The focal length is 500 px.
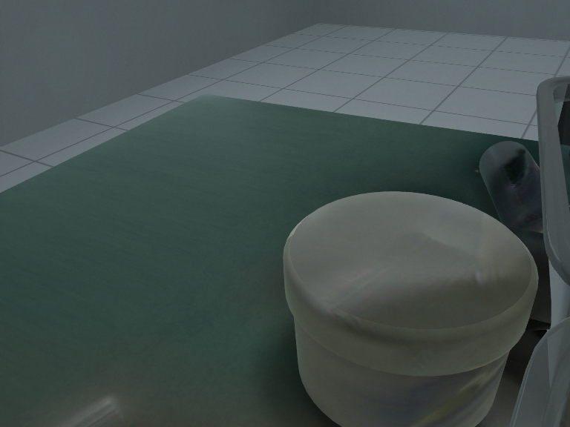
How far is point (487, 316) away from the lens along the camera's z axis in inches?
4.51

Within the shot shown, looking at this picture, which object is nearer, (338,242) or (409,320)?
(409,320)

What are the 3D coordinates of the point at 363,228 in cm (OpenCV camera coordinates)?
(2.3, 0.4, 14.8)

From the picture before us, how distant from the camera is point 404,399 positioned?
0.125 metres

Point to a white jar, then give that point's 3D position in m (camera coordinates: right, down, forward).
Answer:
(404,292), at (0.029, 0.019, 0.123)

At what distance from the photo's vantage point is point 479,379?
0.412 ft

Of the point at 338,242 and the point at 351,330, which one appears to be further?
the point at 338,242

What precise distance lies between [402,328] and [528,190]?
13.0 centimetres

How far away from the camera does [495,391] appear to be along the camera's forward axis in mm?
140

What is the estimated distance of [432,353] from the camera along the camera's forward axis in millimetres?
113

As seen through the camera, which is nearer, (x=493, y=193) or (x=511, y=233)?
(x=511, y=233)

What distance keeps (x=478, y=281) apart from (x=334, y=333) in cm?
3.9

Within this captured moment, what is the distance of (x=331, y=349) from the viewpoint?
124 millimetres

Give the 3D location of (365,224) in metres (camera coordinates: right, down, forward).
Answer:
(0.024, 0.003, 0.150)

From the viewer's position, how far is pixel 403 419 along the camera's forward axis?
0.129 m

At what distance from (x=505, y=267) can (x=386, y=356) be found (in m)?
0.041

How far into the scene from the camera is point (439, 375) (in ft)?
0.383
